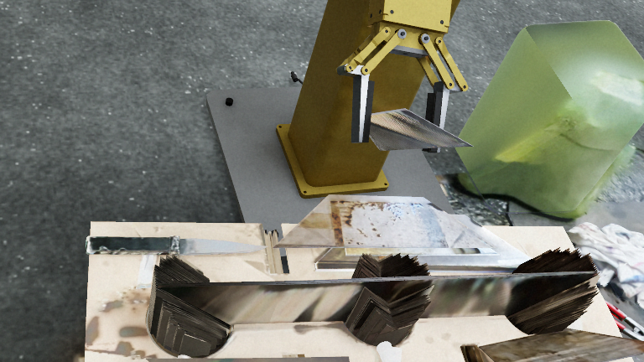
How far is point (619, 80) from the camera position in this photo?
4.297ft

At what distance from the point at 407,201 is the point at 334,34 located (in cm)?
40.1

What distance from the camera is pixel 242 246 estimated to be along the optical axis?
2.686 feet

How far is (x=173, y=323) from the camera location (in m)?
0.677

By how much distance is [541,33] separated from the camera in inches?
53.42

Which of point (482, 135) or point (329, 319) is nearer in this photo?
point (329, 319)

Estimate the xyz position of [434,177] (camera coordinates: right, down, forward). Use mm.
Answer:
(243, -8, 1507)

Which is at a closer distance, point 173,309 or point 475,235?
point 173,309

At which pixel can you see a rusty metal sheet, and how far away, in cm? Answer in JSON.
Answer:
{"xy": [383, 223], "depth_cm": 89.4}

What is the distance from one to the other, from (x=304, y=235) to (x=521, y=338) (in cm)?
28.6

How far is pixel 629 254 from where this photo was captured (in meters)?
1.468

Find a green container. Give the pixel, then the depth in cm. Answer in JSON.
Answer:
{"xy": [545, 89], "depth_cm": 132.5}

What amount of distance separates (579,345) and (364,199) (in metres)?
0.313

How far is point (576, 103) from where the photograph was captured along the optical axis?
128.0cm

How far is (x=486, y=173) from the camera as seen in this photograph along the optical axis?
151.2 cm

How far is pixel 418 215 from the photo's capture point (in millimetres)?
918

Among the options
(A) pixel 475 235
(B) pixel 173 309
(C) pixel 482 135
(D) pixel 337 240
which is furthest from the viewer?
(C) pixel 482 135

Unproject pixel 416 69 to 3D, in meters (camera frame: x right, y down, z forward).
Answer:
(0.163, -0.192, 1.208)

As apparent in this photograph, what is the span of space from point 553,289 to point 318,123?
59.9 cm
